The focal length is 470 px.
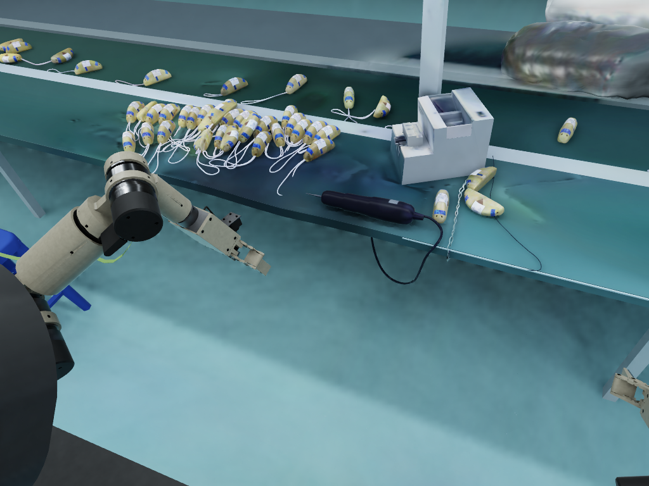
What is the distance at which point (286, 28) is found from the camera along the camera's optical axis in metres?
1.70

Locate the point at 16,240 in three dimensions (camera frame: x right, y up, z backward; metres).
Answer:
(-1.044, 0.010, -1.586)

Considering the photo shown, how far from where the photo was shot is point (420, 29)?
1.60 m

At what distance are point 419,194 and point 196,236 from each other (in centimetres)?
52.4

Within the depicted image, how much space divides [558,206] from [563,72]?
471 mm

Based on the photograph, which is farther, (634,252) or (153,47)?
(153,47)

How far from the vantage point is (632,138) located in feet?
3.69

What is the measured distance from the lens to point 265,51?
1.59 metres

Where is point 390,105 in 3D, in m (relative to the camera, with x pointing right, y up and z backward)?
(0.180, 0.378, -1.289)

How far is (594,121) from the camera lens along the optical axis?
118.3 cm

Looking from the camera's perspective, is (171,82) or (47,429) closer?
(47,429)

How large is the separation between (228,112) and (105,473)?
1179mm

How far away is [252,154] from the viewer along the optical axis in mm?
1192

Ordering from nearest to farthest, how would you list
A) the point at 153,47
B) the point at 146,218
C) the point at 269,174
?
the point at 146,218 → the point at 269,174 → the point at 153,47

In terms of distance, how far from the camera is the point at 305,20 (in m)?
1.74

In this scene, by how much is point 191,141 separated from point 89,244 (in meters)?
0.72

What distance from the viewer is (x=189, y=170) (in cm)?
118.3
